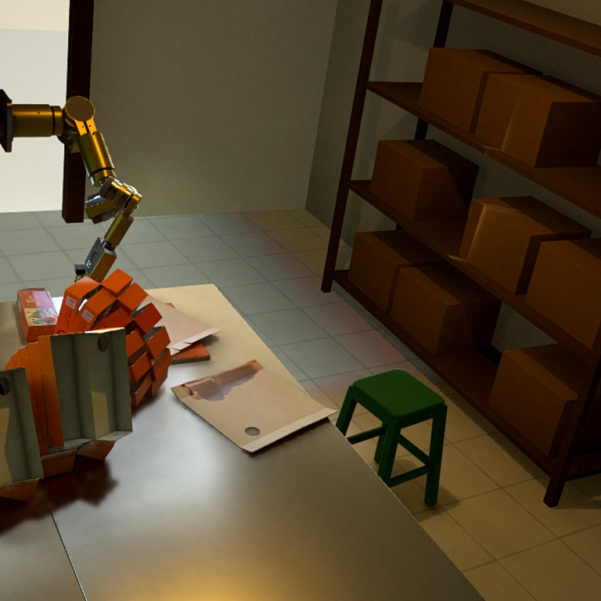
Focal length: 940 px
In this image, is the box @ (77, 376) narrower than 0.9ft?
Yes.

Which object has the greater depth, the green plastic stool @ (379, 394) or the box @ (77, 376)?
green plastic stool

